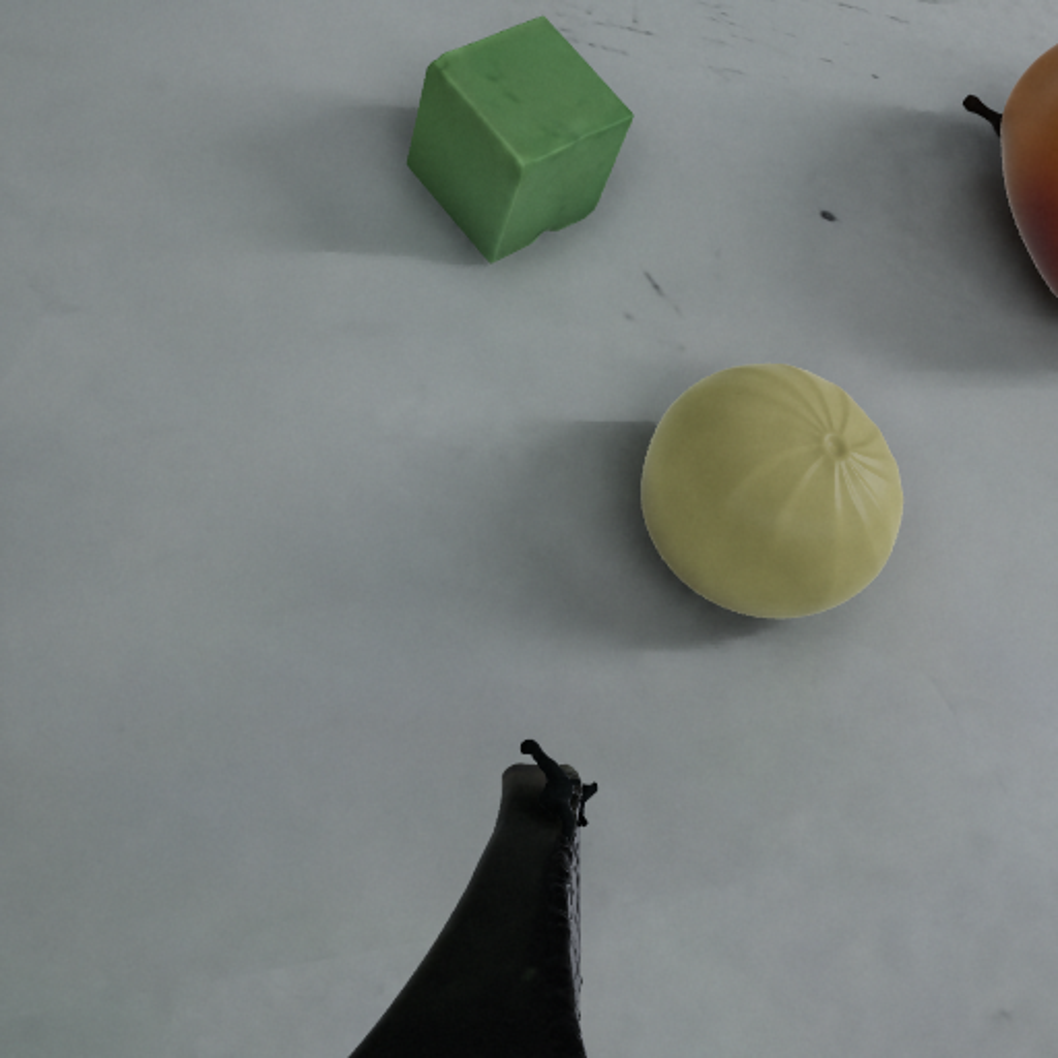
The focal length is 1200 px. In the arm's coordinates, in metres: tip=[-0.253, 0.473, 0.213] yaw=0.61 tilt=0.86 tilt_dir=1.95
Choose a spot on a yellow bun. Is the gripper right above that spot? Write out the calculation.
Yellow bun: at (771, 534)
Going straight down, the gripper lands at: (598, 966)
Gap right in the picture ≈ 0.030 m
Gap up in the picture ≈ 0.076 m
Picture right, in the arm's axes = (cos(yaw), sin(yaw)) = (cos(0.61), sin(0.61)) = (0.820, 0.573)
Picture up, in the arm's axes = (-sin(yaw), cos(yaw)) = (-0.573, 0.820)
Move = gap right × picture right + gap up × picture up = 0.030 × (0.820, 0.573) + 0.076 × (-0.573, 0.820) = (-0.019, 0.080) m
New position = tip + move = (-0.253, 0.473) + (-0.019, 0.080) = (-0.272, 0.553) m
Length of the move = √((-0.019)² + 0.080²) = 0.082 m
Lined up (within 0.02 m)? 0.082 ≥ 0.02, so no
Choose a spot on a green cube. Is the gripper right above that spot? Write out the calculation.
Green cube: at (548, 168)
Going straight down, the gripper lands at: (598, 966)
Gap right in the picture ≈ -0.010 m
Gap up in the picture ≈ 0.163 m
Picture right, in the arm's axes = (cos(yaw), sin(yaw)) = (cos(0.61), sin(0.61)) = (0.820, 0.573)
Picture up, in the arm's axes = (-sin(yaw), cos(yaw)) = (-0.573, 0.820)
Move = gap right × picture right + gap up × picture up = -0.010 × (0.820, 0.573) + 0.163 × (-0.573, 0.820) = (-0.102, 0.128) m
New position = tip + move = (-0.253, 0.473) + (-0.102, 0.128) = (-0.355, 0.601) m
Length of the move = √((-0.102)² + 0.128²) = 0.164 m
Lined up (within 0.02 m)? 0.164 ≥ 0.02, so no
